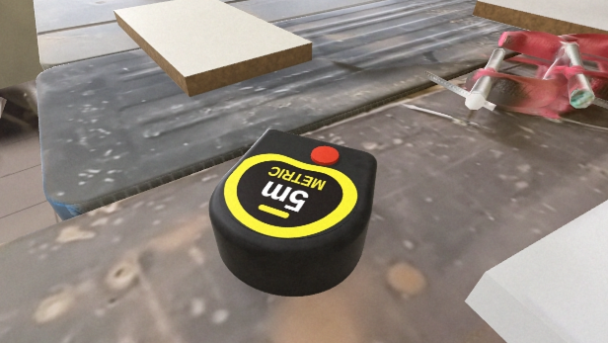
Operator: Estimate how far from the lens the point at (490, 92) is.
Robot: 9.5 inches.
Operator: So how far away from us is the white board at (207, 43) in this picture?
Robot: 11.5 inches.
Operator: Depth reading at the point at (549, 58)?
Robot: 11.8 inches.
